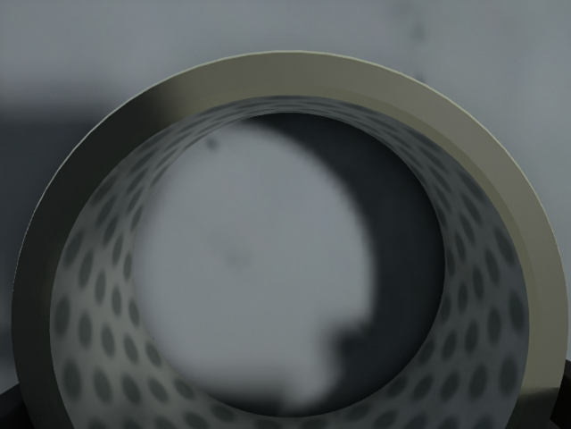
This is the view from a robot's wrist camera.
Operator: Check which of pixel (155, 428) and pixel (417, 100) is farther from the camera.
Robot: That's pixel (155, 428).
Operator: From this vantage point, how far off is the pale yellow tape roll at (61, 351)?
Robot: Estimated at 88 millimeters.
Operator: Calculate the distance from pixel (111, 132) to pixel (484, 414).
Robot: Close to 78 millimeters.
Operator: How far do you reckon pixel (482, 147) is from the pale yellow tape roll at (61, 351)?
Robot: Looks like 75 millimeters.
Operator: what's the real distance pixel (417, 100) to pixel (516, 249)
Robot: Straight line: 28 millimeters.
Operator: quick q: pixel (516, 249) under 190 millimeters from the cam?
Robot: yes
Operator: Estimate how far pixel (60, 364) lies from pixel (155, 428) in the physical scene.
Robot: Just about 30 millimeters.
